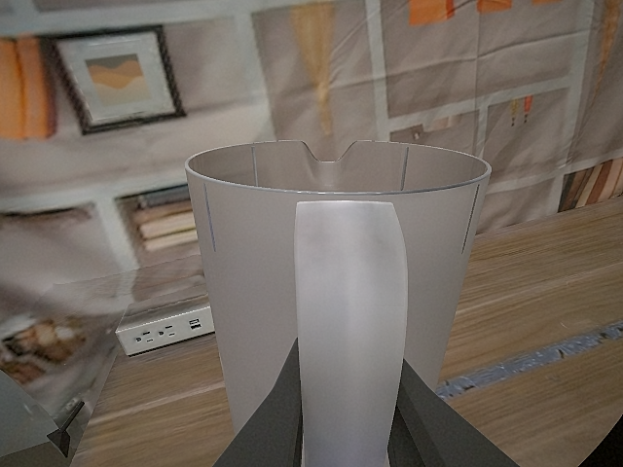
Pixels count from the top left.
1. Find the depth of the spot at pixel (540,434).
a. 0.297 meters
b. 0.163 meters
a
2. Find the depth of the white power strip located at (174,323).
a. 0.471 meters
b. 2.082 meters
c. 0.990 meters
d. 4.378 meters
a
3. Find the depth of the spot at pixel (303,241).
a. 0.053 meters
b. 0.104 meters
b
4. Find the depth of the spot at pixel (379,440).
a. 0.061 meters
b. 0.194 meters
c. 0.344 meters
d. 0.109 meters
d
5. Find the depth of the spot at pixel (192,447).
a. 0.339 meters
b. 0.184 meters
a
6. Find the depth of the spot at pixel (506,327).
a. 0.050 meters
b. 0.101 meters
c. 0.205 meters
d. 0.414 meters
d
